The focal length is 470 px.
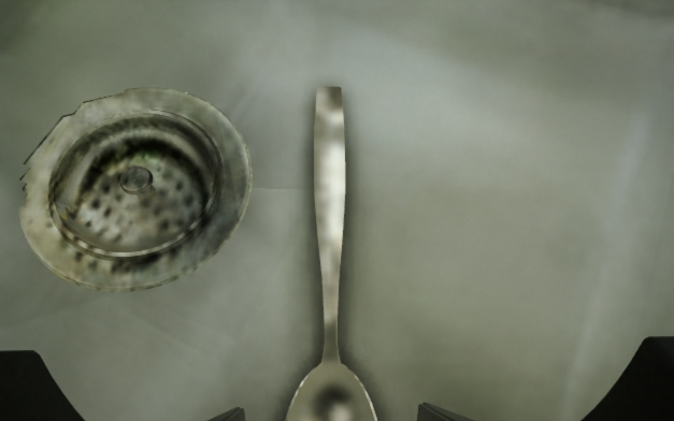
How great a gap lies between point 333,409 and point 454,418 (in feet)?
0.30

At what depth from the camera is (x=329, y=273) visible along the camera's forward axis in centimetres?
20.9

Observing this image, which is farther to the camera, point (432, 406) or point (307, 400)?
point (307, 400)

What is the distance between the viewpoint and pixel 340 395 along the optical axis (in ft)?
0.66

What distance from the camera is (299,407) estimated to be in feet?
0.65

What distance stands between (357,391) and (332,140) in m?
0.12

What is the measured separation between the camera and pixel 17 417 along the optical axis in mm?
46

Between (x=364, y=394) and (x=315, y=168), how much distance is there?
0.351 feet

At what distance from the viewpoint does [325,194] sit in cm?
22.7

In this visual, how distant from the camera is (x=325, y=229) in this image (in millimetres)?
217

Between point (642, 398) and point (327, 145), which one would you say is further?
point (327, 145)

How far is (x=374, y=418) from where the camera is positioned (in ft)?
0.63

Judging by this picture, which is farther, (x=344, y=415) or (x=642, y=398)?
(x=344, y=415)

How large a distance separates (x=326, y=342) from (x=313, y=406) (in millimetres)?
27

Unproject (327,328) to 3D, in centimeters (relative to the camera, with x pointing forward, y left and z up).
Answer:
(20.1, 0.4, -5.0)

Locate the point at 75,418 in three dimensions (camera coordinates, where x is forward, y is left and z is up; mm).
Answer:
(56, 31, -25)

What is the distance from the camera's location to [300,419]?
0.641 feet

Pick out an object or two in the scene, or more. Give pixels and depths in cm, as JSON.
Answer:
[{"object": "metal spoon", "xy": [339, 386], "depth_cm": 20.3}]
